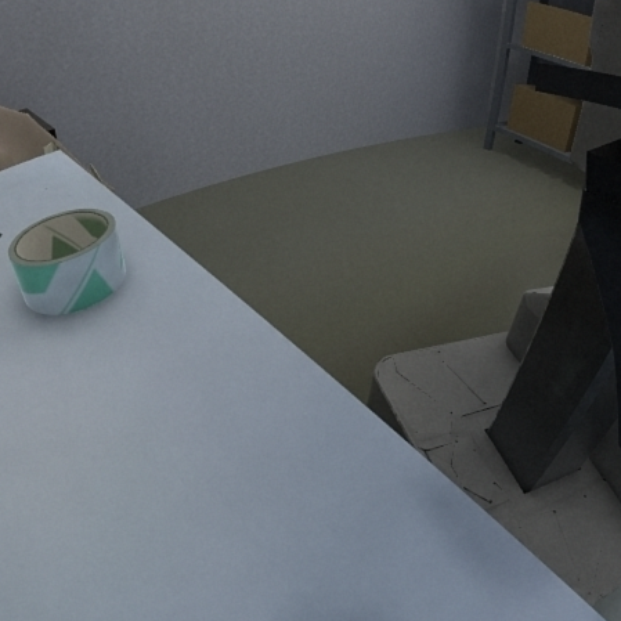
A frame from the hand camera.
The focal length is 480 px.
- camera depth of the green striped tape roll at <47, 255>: 37.2 centimetres.
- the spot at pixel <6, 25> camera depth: 108.1 centimetres.
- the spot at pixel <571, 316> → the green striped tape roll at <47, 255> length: 53.6 centimetres.
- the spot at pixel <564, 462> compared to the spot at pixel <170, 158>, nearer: The spot at pixel <564, 462>.
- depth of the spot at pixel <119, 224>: 44.5 centimetres.
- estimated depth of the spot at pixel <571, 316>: 48.1 centimetres.
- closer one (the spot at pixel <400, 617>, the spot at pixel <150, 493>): The spot at pixel <400, 617>.
